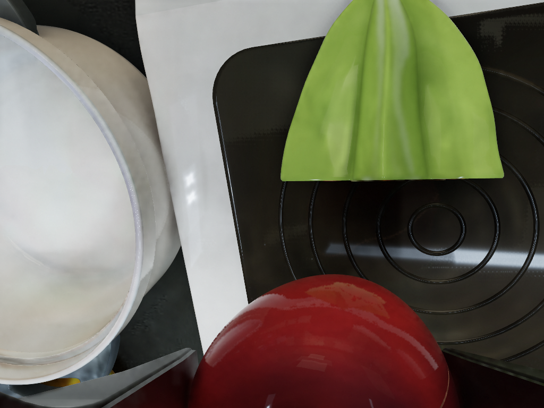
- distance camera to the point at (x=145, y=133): 0.18 metres
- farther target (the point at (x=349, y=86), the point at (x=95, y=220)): the point at (x=95, y=220)
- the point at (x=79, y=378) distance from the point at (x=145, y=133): 0.09 metres
